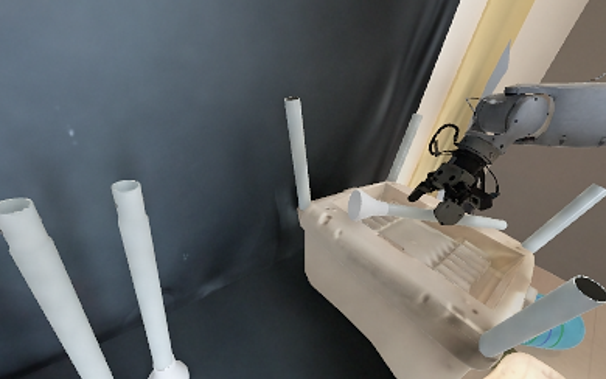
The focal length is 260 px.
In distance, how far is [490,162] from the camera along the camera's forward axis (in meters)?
0.525

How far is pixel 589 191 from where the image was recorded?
1.658 feet

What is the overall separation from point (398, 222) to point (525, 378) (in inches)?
54.98

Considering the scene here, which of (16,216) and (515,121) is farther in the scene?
(515,121)

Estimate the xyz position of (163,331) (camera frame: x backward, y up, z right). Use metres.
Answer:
(-0.349, -0.202, -0.196)

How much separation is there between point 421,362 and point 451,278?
164 millimetres

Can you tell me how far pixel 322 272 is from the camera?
0.599m

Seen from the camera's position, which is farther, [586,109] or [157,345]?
[586,109]

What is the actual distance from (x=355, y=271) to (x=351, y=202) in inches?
5.74

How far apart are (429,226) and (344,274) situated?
0.290 m

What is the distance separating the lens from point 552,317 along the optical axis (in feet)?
0.856

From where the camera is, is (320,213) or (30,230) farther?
(320,213)

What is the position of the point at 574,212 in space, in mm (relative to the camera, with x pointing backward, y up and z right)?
(-517, -48, 531)

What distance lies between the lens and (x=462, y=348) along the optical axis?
0.360 metres

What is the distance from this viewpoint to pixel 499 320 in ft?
1.231

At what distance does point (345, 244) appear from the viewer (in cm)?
49.2

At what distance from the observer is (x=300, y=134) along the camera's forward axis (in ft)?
1.604
